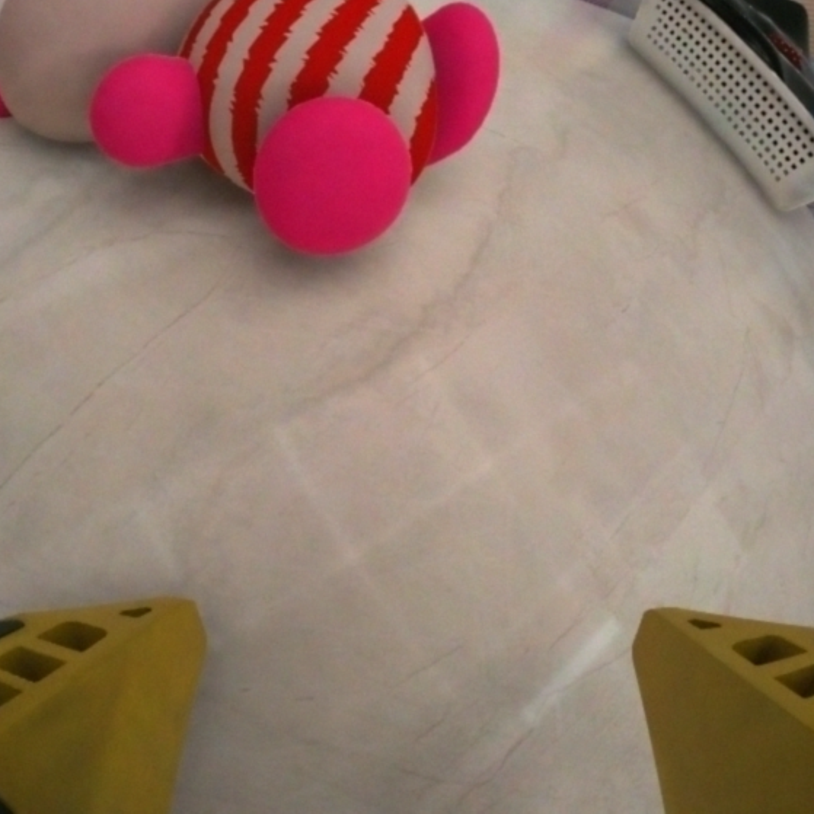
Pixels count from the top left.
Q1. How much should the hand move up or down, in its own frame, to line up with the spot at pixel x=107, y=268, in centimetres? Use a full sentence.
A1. The up/down offset of the spot at pixel x=107, y=268 from the tool axis, in the end effector's frame, is 6.8 centimeters up.

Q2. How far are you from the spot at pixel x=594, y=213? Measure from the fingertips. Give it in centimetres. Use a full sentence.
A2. The spot at pixel x=594, y=213 lies roughly 23.4 centimeters from the fingertips.

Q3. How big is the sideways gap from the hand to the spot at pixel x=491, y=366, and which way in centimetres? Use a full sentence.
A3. The lateral shift required before the jaws line up with the spot at pixel x=491, y=366 is 2.4 centimeters right.

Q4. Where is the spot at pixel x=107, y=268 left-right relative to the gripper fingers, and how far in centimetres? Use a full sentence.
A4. The horizontal offset in the image from the tool tip to the spot at pixel x=107, y=268 is 9.9 centimeters left.

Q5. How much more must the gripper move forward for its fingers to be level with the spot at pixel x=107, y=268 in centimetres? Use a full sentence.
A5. Depth-wise, along the approach, the spot at pixel x=107, y=268 lies in front of the fingers by 6.8 centimeters.

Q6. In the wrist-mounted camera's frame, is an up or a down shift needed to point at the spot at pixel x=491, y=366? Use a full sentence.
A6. To line up on the spot at pixel x=491, y=366, the camera view shows the gripper should go up.

